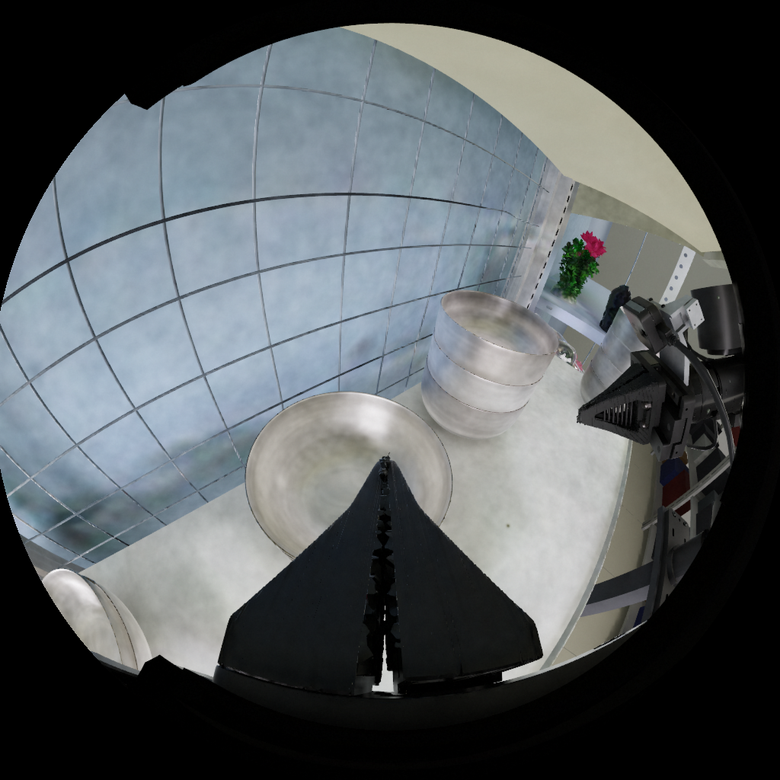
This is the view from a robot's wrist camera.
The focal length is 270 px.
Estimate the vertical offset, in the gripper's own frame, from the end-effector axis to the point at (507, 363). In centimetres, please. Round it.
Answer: Go 1 cm down.
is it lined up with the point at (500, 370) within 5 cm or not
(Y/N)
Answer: N
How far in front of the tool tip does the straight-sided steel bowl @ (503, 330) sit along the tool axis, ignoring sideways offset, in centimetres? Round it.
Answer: 24 cm ahead.
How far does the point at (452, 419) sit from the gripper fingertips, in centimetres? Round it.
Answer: Distance is 20 cm.
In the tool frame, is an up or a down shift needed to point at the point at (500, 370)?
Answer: You'd move down.
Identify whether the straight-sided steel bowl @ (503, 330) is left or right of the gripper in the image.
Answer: Right!
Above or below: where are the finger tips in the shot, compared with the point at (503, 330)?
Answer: The finger tips appear below the point at (503, 330) in the shot.
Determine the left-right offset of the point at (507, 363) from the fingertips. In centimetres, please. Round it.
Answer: Something like 10 cm to the right.
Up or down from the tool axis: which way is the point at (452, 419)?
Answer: It's down in the gripper's frame.
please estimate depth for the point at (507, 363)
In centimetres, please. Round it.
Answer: Depth: 22 cm.
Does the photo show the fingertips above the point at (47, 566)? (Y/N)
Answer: Y.
